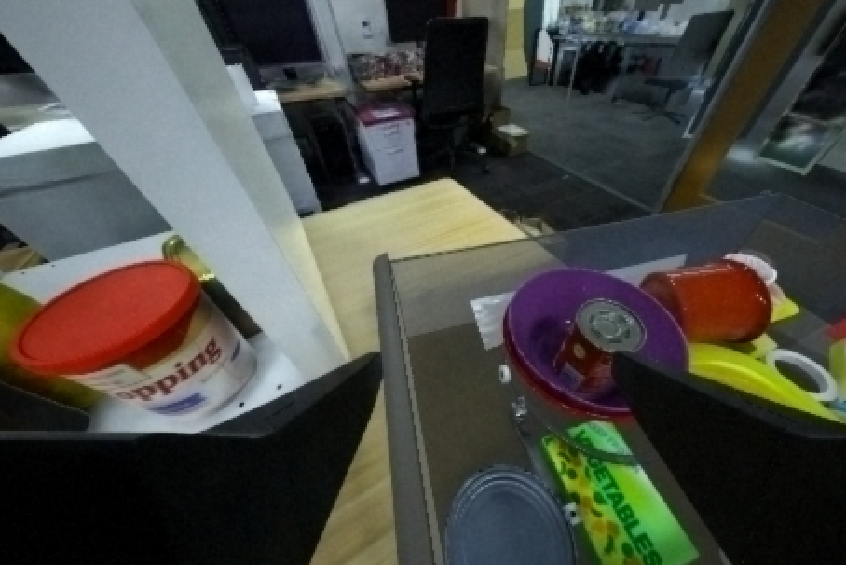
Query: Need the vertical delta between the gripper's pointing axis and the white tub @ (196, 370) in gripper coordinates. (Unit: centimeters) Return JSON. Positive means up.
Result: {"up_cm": -6.1}
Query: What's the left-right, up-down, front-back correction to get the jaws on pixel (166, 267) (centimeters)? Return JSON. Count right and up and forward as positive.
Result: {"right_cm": -24.4, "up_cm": 1.4, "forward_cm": 11.3}
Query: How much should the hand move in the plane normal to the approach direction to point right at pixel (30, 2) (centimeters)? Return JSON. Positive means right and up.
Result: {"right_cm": -14.9, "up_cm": 12.0}
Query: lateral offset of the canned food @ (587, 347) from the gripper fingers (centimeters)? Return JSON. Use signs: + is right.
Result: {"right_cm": 9.1}
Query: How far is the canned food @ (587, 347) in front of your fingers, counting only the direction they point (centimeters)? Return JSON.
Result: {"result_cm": 12.1}
